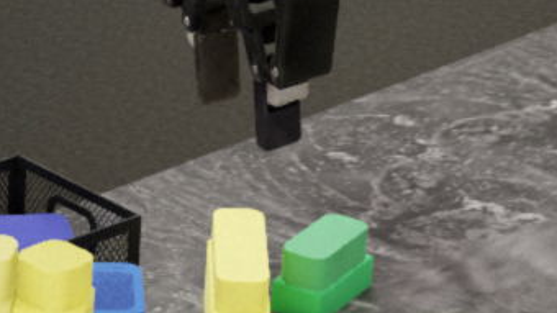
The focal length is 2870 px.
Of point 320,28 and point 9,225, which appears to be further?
point 9,225

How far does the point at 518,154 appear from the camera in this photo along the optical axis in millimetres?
1824

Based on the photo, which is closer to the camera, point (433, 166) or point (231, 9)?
point (231, 9)

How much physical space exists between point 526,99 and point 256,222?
0.390 meters

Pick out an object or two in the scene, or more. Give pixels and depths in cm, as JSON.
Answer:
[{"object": "black mesh tray", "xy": [17, 179], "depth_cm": 163.2}, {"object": "green block", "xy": [330, 244], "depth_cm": 159.6}, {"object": "small yellow block", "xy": [46, 282], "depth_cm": 124.6}]

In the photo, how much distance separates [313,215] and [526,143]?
0.189 meters

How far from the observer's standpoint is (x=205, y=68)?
1.410 metres

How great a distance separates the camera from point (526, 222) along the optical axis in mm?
1732

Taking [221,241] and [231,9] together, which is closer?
[231,9]

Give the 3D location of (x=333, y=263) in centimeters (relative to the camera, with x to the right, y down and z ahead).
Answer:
(3.0, 5.9, 159.0)

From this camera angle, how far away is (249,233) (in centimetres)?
155.7

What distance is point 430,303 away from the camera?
1.623 metres

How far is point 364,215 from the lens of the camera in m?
1.725

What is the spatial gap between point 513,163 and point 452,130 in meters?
0.059

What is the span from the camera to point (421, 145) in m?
1.828

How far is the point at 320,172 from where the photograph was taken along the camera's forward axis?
177.8 centimetres

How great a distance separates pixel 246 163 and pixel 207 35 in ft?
1.268

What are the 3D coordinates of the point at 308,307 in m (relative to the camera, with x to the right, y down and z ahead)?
(0.017, 0.083, 1.589)
